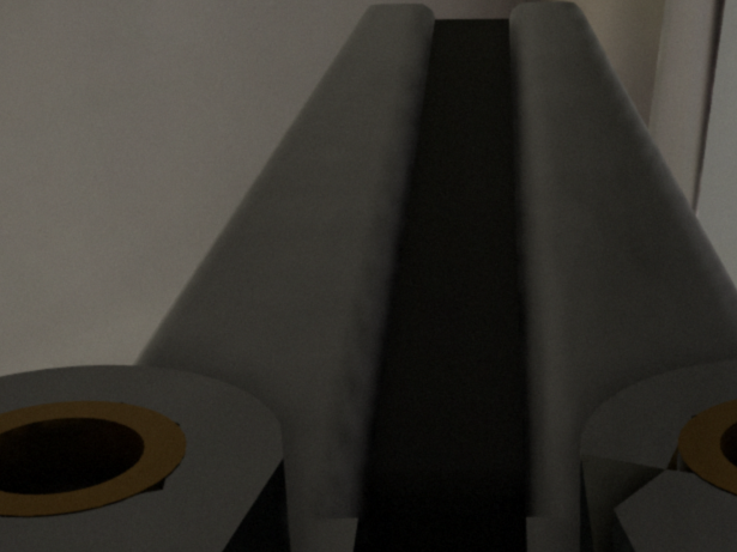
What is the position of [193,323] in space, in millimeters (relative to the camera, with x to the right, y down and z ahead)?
(-6, 2, 61)

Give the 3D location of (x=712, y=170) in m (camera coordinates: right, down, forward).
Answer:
(0.067, -0.021, 0.342)

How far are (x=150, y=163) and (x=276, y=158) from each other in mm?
185

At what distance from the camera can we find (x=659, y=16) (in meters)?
0.25

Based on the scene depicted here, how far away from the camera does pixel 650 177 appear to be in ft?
0.25

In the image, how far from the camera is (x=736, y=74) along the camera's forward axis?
332mm

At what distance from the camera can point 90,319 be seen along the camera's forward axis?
0.884 feet

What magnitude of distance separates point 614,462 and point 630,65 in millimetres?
224

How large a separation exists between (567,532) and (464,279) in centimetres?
2.1

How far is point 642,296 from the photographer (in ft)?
0.20

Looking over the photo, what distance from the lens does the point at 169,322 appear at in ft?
0.20

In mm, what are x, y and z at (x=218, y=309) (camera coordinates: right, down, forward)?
(-5, 1, 63)

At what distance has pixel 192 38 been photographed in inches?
10.07

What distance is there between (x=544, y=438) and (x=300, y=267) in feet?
0.06

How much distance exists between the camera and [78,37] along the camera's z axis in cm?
24.5

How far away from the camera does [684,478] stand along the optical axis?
39 mm

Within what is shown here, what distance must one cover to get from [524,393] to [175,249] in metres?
0.22

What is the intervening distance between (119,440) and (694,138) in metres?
0.23
